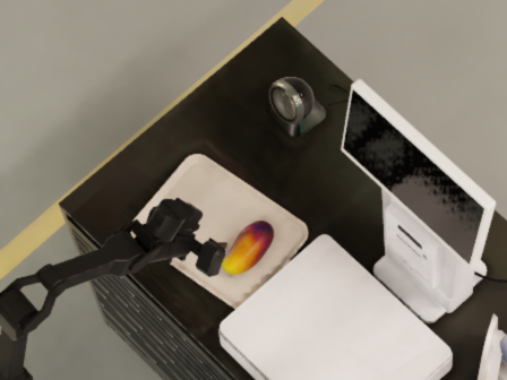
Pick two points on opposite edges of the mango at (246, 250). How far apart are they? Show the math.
Real span ≈ 12.9 cm
Endpoints: (232, 273), (266, 221)
Apparent span = √((266 - 232)² + (273 - 221)²) = 62 px
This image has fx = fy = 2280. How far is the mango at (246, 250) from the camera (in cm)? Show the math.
Depth = focal length · real span / apparent span = 2280 · 12.9 / 62 = 474.4 cm
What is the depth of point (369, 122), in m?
4.13
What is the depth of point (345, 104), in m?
4.78
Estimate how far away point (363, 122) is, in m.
4.15
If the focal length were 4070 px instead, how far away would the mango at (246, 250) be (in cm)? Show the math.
Depth = focal length · real span / apparent span = 4070 · 12.9 / 62 = 846.8 cm
